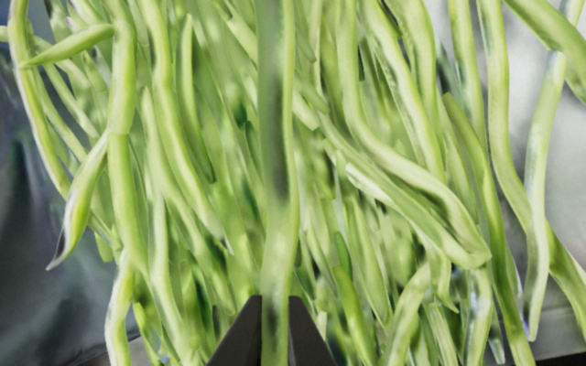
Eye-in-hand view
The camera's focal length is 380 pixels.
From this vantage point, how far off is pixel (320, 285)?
Approximately 18.7 cm.
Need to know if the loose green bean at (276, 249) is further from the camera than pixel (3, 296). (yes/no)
No
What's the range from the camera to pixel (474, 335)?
Pixel (474, 335) sits about 16.6 cm away.
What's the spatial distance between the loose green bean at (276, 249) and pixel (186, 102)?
The distance is about 8.4 cm.
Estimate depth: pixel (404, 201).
About 15.6 cm.
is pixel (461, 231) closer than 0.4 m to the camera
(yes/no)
Yes
